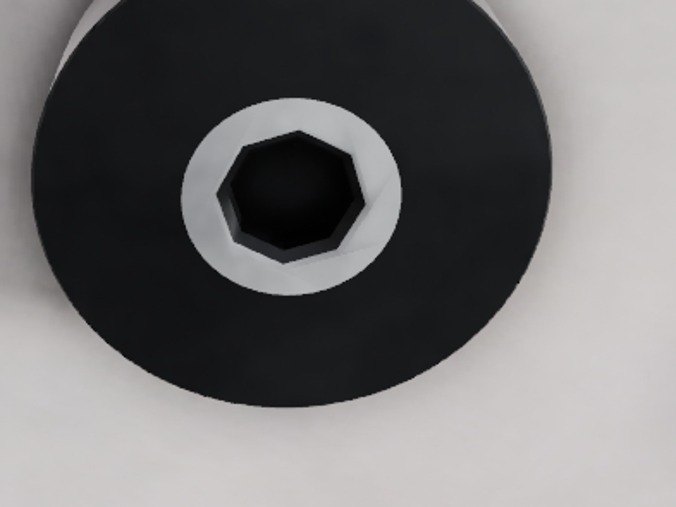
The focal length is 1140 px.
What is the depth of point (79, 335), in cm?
14.0
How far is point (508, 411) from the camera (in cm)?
14.5
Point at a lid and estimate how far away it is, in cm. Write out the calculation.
Position in the image: (286, 114)
Edge pixels: (31, 163), (551, 163)
Span in the image = 551 - 31 = 520 px
Physical span ≈ 5.1 cm
Distance from the camera = focal length · physical span / span in the image = 1140 · 5.1 / 520 = 11.2 cm
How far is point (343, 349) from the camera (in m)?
0.123
